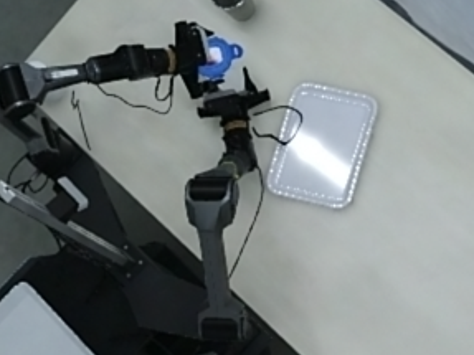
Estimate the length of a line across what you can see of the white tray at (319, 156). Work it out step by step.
Actual span ~ 25.6 cm
Edge pixels: (305, 201), (338, 89)
Apparent span = sqrt((338 - 305)**2 + (201 - 89)**2) = 117 px
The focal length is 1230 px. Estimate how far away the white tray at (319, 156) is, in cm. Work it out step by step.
Depth = focal length * actual span / apparent span = 1230 * 25.6 / 117 = 269.1 cm
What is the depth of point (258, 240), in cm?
271.6
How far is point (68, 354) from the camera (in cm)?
279.4
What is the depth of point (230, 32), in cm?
280.9
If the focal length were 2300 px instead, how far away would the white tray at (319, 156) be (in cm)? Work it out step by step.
Depth = focal length * actual span / apparent span = 2300 * 25.6 / 117 = 503.2 cm
